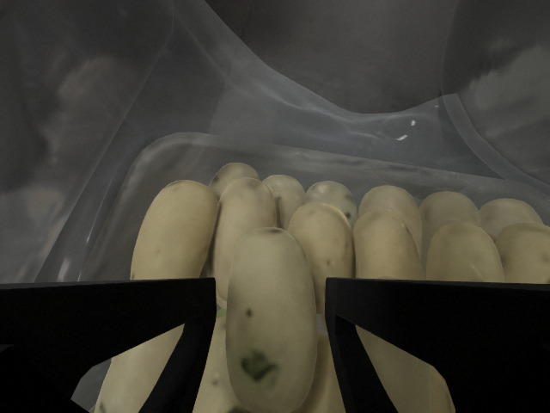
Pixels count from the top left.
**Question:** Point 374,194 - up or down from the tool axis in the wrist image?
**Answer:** Up

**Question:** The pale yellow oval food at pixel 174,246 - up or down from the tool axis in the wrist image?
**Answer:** Up

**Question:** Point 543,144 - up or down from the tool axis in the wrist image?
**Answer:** Up

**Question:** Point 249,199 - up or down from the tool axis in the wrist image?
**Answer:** Up

